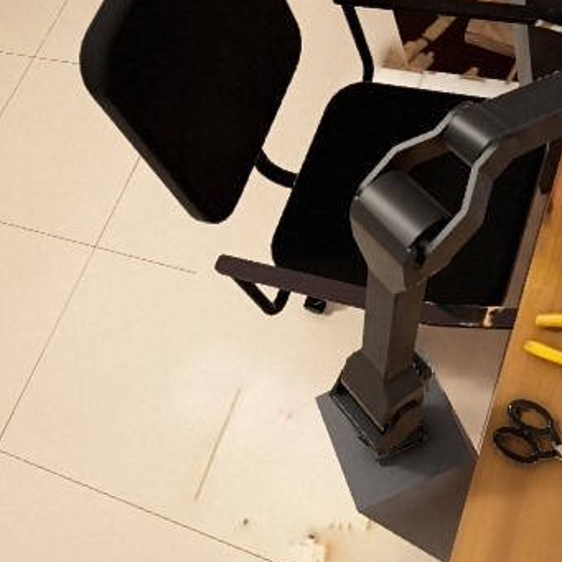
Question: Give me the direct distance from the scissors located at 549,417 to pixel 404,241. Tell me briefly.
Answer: Somewhere around 15.2 inches.

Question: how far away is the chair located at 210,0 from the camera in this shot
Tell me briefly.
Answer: It's roughly 43.4 inches from the lens.

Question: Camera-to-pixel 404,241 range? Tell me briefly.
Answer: About 22.9 inches.

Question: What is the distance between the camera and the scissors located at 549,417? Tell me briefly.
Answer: It's 34.0 inches away.

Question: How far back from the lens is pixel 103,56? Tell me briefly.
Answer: 37.5 inches, roughly.

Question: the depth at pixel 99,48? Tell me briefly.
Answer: Roughly 37.5 inches.

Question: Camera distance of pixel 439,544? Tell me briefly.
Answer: I'd estimate 50.7 inches.

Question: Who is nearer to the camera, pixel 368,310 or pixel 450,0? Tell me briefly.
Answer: Pixel 368,310 is closer to the camera.

